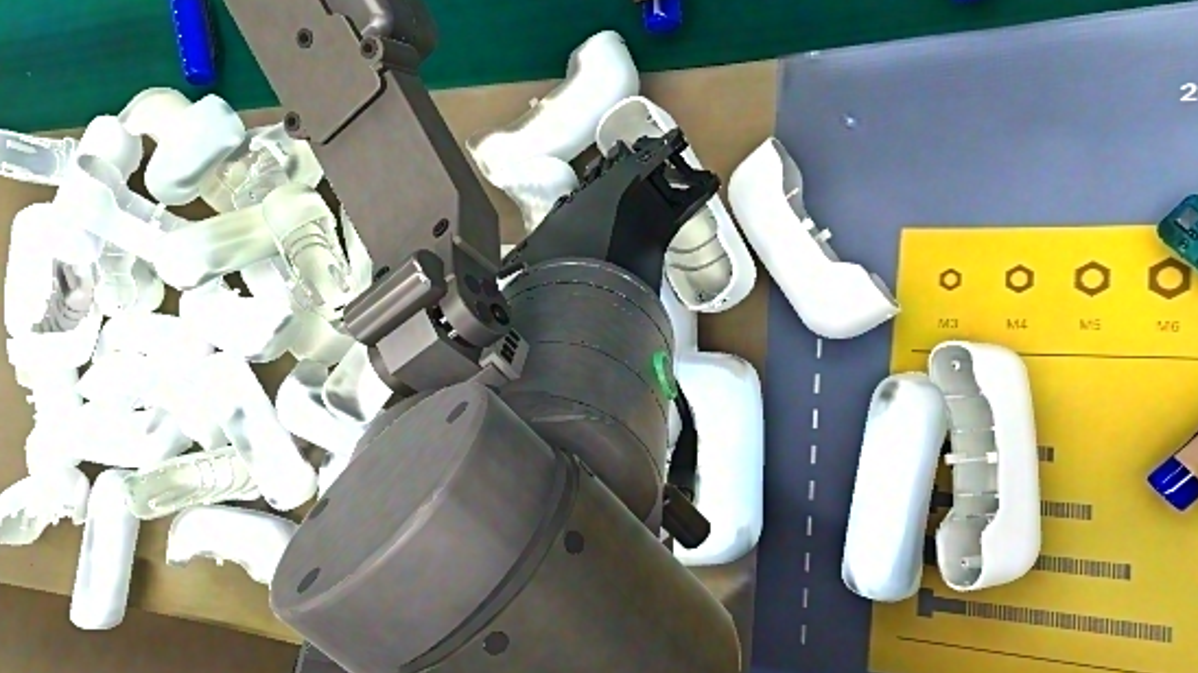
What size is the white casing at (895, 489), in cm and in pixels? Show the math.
Physical size ≈ 9.3 cm
Edges: (876, 598), (916, 371)
Size in pixels = sqrt((916 - 876)^2 + (598 - 371)^2) = 230 px
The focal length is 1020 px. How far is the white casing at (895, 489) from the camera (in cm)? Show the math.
Distance = focal length * physical size / size in pixels = 1020 * 9.3 / 230 = 41.2 cm
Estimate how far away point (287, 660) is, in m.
1.567
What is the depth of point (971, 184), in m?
0.435
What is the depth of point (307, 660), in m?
0.242
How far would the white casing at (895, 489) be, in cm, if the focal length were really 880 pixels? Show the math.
Distance = focal length * physical size / size in pixels = 880 * 9.3 / 230 = 35.6 cm
